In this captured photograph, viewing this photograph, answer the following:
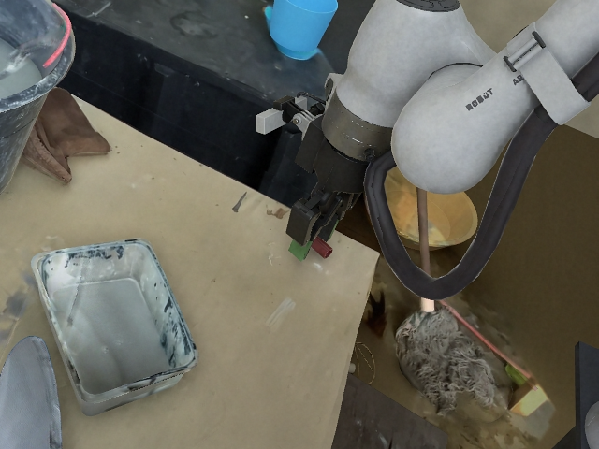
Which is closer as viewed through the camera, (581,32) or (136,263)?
(581,32)

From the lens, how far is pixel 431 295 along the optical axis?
689 mm

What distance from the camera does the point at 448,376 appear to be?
69.76 inches

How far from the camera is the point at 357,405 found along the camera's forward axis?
113.0 cm

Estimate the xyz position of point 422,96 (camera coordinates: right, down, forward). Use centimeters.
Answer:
(10.8, -11.2, 63.1)

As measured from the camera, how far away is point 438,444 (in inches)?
44.12

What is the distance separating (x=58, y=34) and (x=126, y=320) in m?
0.330

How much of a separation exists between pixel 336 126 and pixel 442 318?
122.9 centimetres

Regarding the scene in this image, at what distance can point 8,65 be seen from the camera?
2.741ft

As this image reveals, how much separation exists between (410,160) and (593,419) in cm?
44.4

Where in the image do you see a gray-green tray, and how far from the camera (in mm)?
[131, 345], 760 mm

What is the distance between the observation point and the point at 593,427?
0.848 meters

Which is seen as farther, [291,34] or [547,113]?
[291,34]

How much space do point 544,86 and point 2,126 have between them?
51.8 centimetres

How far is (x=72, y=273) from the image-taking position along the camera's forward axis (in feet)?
2.564

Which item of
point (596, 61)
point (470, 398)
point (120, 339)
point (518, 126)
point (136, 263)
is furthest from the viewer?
point (470, 398)

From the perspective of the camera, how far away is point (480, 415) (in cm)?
170.0

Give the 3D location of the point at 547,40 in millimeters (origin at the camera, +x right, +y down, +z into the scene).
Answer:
(191, -142, 557)
